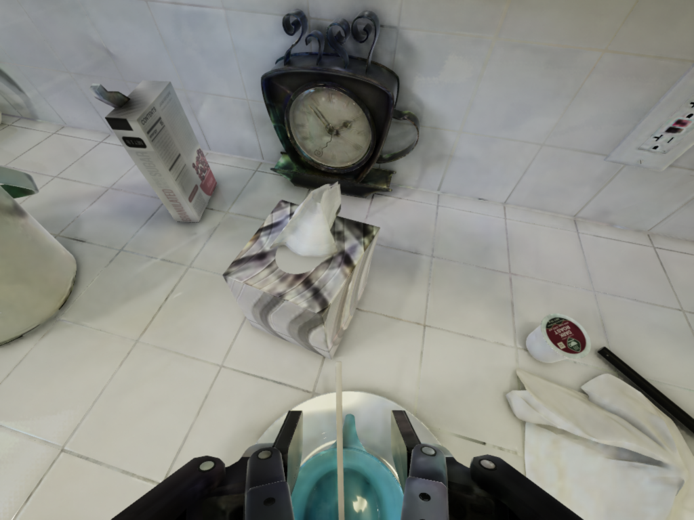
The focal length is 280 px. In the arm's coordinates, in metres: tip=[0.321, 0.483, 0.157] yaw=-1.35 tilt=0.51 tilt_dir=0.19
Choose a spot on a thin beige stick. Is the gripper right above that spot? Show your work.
Thin beige stick: pixel (338, 384)
Going straight down, the gripper lands at: (345, 436)
Gap right in the picture ≈ -0.006 m
Gap up in the picture ≈ 0.033 m
Picture right, in the arm's axes = (cos(yaw), sin(yaw)) = (cos(-1.35), sin(-1.35)) = (0.219, -0.976)
Picture up, in the arm's axes = (-sin(yaw), cos(yaw)) = (0.976, 0.219)
Move = gap right × picture right + gap up × picture up = -0.006 × (0.219, -0.976) + 0.033 × (0.976, 0.219) = (0.031, 0.013) m
Target = tip + move = (0.321, 0.483) + (0.031, 0.013) = (0.352, 0.496) m
Length of the move = √(0.031² + 0.013²) = 0.034 m
Lined up (within 0.02 m)? 0.034 ≥ 0.02, so no
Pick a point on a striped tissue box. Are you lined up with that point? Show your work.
Striped tissue box: pixel (269, 294)
Going straight down, the gripper lands at: (345, 436)
Gap right in the picture ≈ -0.064 m
Gap up in the picture ≈ 0.098 m
Picture right, in the arm's axes = (cos(yaw), sin(yaw)) = (cos(-1.35), sin(-1.35)) = (0.219, -0.976)
Picture up, in the arm's axes = (-sin(yaw), cos(yaw)) = (0.976, 0.219)
Move = gap right × picture right + gap up × picture up = -0.064 × (0.219, -0.976) + 0.098 × (0.976, 0.219) = (0.082, 0.084) m
Target = tip + move = (0.321, 0.483) + (0.082, 0.084) = (0.403, 0.567) m
Length of the move = √(0.082² + 0.084²) = 0.117 m
Lined up (within 0.02 m)? 0.117 ≥ 0.02, so no
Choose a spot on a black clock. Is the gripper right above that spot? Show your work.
Black clock: pixel (314, 105)
Going straight down, the gripper lands at: (345, 436)
Gap right in the picture ≈ -0.044 m
Gap up in the picture ≈ 0.375 m
Picture right, in the arm's axes = (cos(yaw), sin(yaw)) = (cos(-1.35), sin(-1.35)) = (0.219, -0.976)
Picture up, in the arm's axes = (-sin(yaw), cos(yaw)) = (0.976, 0.219)
Move = gap right × picture right + gap up × picture up = -0.044 × (0.219, -0.976) + 0.375 × (0.976, 0.219) = (0.356, 0.125) m
Target = tip + move = (0.321, 0.483) + (0.356, 0.125) = (0.677, 0.608) m
Length of the move = √(0.356² + 0.125²) = 0.377 m
Lined up (within 0.02 m)? 0.377 ≥ 0.02, so no
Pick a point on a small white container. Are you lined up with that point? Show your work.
Small white container: pixel (556, 335)
Going straight down, the gripper lands at: (345, 436)
Gap right in the picture ≈ 0.229 m
Gap up in the picture ≈ 0.094 m
Picture right, in the arm's axes = (cos(yaw), sin(yaw)) = (cos(-1.35), sin(-1.35)) = (0.219, -0.976)
Picture up, in the arm's axes = (-sin(yaw), cos(yaw)) = (0.976, 0.219)
Move = gap right × picture right + gap up × picture up = 0.229 × (0.219, -0.976) + 0.094 × (0.976, 0.219) = (0.142, -0.203) m
Target = tip + move = (0.321, 0.483) + (0.142, -0.203) = (0.463, 0.280) m
Length of the move = √(0.142² + (-0.203)²) = 0.248 m
Lined up (within 0.02 m)? 0.248 ≥ 0.02, so no
